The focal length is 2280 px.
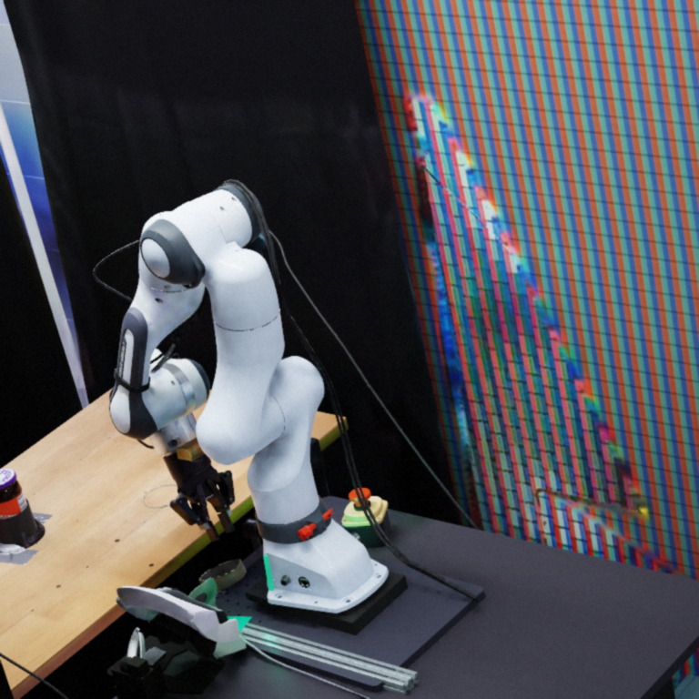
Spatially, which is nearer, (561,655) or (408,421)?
(561,655)

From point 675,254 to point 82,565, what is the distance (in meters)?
1.231

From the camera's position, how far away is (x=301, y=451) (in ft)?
12.601

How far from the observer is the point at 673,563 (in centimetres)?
450.3

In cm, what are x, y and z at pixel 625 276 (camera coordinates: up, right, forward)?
(13.6, 51.4, 424.7)

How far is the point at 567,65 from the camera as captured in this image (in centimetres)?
409.2

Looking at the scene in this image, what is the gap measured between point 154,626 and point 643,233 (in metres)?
1.152

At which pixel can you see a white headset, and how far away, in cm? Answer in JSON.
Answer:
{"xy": [207, 642], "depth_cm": 378.6}

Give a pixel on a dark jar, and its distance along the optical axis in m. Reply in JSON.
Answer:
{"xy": [9, 500], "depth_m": 4.294}

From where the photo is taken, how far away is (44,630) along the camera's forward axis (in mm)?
4055

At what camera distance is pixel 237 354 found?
3.707 meters

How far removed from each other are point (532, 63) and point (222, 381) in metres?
0.880

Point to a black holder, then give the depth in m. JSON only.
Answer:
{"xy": [20, 536], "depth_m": 4.323}

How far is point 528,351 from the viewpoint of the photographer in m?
4.492

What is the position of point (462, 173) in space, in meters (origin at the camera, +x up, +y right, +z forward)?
(0.338, 0.217, 4.381)

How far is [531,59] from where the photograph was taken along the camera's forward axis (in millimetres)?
4138

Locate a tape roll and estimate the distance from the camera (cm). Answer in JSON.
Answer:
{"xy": [229, 574], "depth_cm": 404.6}

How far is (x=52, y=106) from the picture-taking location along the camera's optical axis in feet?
15.845

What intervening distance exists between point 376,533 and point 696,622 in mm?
585

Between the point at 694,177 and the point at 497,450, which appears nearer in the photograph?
the point at 694,177

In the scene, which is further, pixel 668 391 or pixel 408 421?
pixel 408 421
